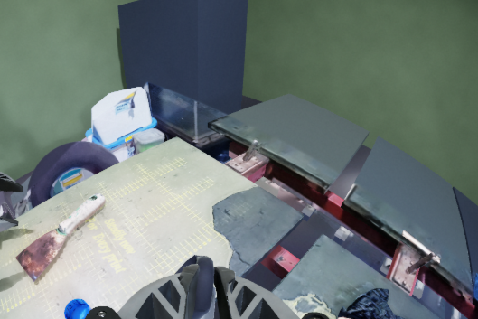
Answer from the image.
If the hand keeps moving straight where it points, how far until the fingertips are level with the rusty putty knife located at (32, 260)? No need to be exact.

Measured along the approach axis, the fingertips are short of the rusty putty knife located at (32, 260) by 0.21 m.

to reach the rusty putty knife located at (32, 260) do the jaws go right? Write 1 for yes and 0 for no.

0

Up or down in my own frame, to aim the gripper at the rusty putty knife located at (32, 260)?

In the tool frame, pointing straight at the rusty putty knife located at (32, 260) requires the gripper to move down.

